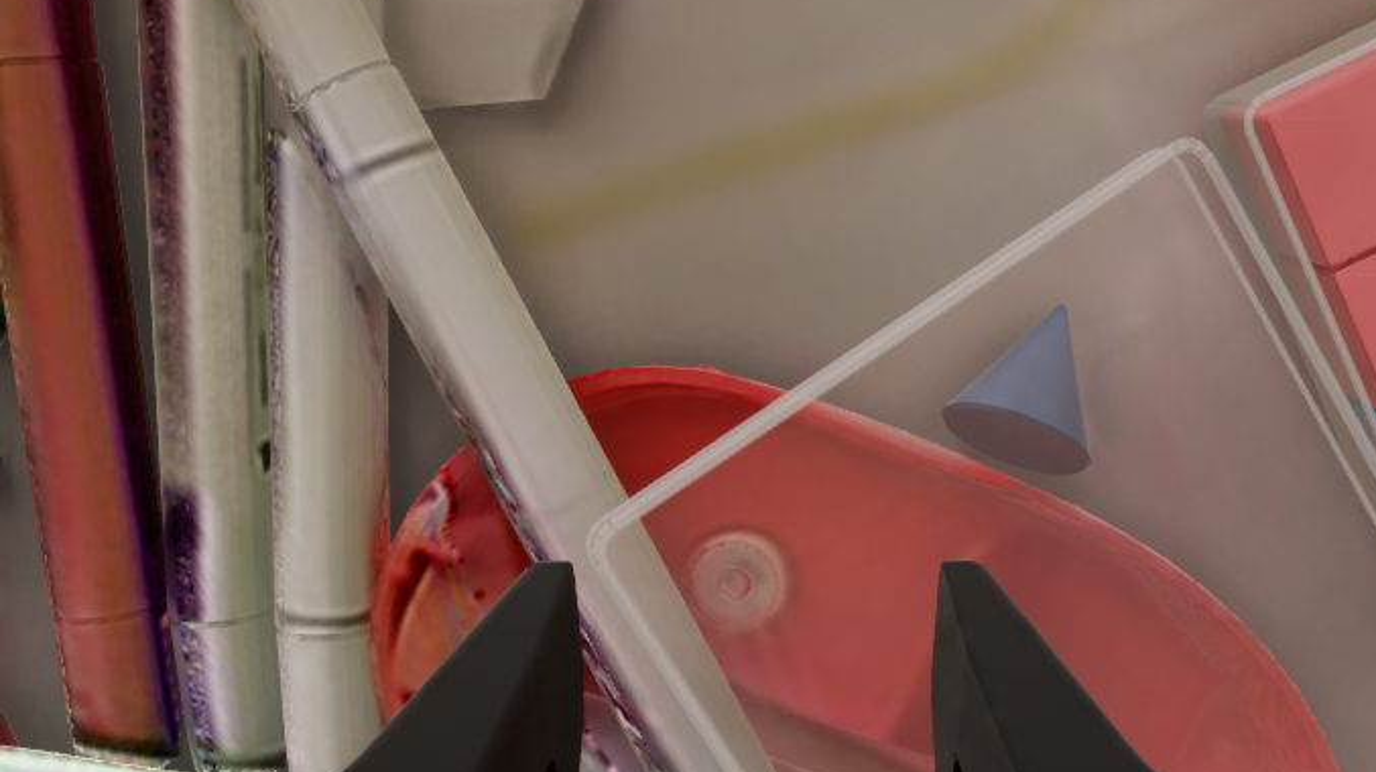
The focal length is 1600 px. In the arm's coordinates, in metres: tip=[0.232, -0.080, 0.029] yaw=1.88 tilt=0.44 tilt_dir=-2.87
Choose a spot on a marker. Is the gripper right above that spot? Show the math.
Marker: at (127, 683)
Spot straight below the gripper: (755, 463)
Offset right in the image ~ -0.080 m
Offset up in the image ~ -0.033 m
Image right, in the arm's axes = (cos(yaw), sin(yaw)) = (cos(1.88), sin(1.88)) = (-0.304, 0.953)
Image up, in the arm's axes = (-sin(yaw), cos(yaw)) = (-0.953, -0.304)
Move = offset right * image right + offset up * image up = -0.080 * (-0.304, 0.953) + (-0.033) * (-0.953, -0.304) = (0.056, -0.066) m
Goal = tip + move = (0.232, -0.080) + (0.056, -0.066) = (0.288, -0.146) m
Distance to move = sqrt(0.056**2 + (-0.066)**2) = 0.087 m
Lined up (within 0.02 m)? 0.087 >= 0.02, so no
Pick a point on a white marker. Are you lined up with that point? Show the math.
White marker: at (446, 324)
Spot straight below the gripper: (755, 463)
Offset right in the image ~ -0.035 m
Offset up in the image ~ 0.014 m
Image right, in the arm's axes = (cos(yaw), sin(yaw)) = (cos(1.88), sin(1.88)) = (-0.304, 0.953)
Image up, in the arm's axes = (-sin(yaw), cos(yaw)) = (-0.953, -0.304)
Move = offset right * image right + offset up * image up = -0.035 * (-0.304, 0.953) + 0.014 * (-0.953, -0.304) = (-0.003, -0.038) m
Goal = tip + move = (0.232, -0.080) + (-0.003, -0.038) = (0.229, -0.118) m
Distance to move = sqrt((-0.003)**2 + (-0.038)**2) = 0.038 m
Lined up (within 0.02 m)? 0.038 >= 0.02, so no
